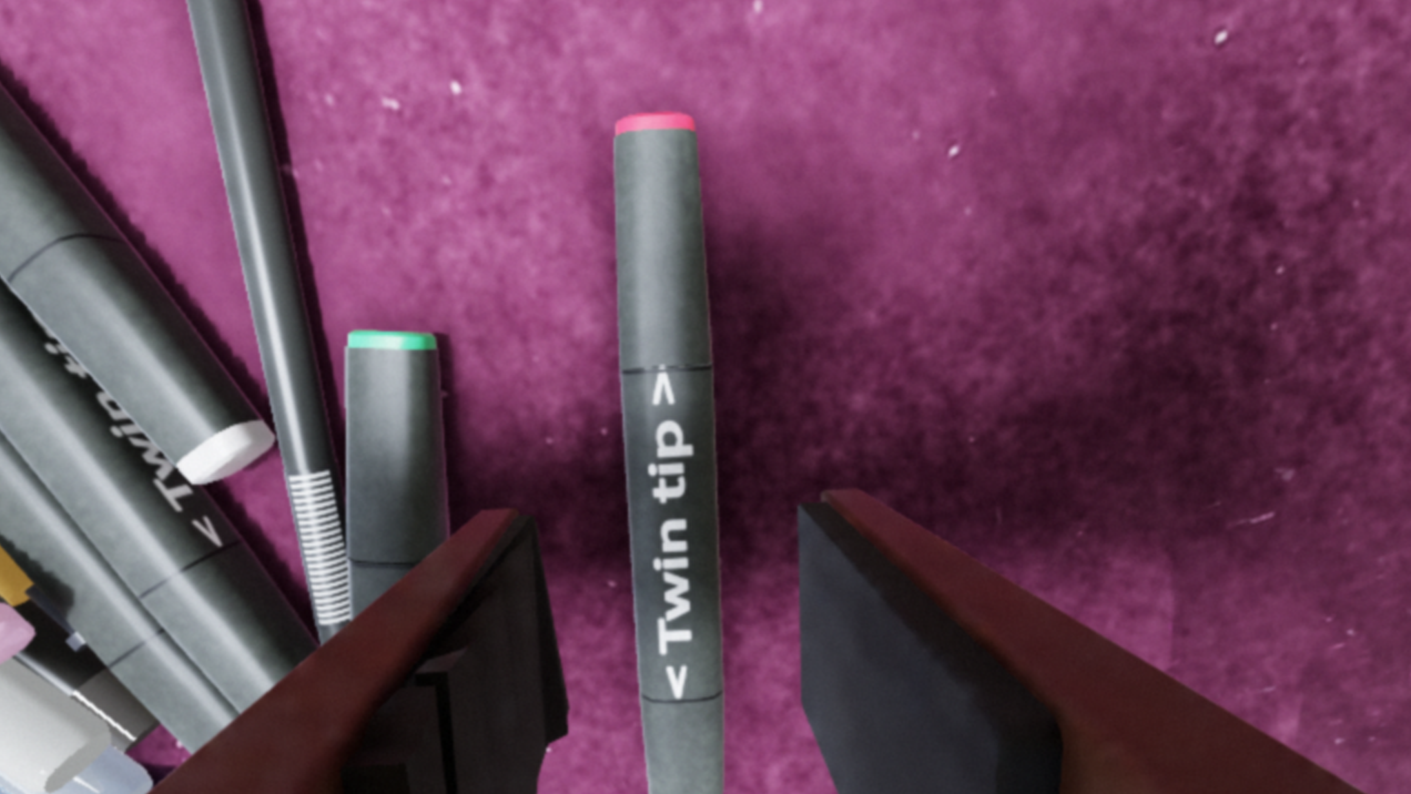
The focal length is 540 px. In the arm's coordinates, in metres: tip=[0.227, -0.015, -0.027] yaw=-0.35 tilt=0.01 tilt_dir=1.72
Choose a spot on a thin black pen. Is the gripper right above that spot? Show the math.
Thin black pen: pixel (326, 554)
Going straight down, the gripper lands at: (667, 528)
Gap right in the picture ≈ -0.062 m
Gap up in the picture ≈ -0.002 m
Picture right, in the arm's axes = (cos(yaw), sin(yaw)) = (cos(-0.35), sin(-0.35)) = (0.939, -0.343)
Picture up, in the arm's axes = (-sin(yaw), cos(yaw)) = (0.343, 0.939)
Move = gap right × picture right + gap up × picture up = -0.062 × (0.939, -0.343) + (-0.002) × (0.343, 0.939) = (-0.059, 0.019) m
New position = tip + move = (0.227, -0.015) + (-0.059, 0.019) = (0.168, 0.004) m
Length of the move = √((-0.059)² + 0.019²) = 0.062 m
Lined up (within 0.02 m)? 0.062 ≥ 0.02, so no
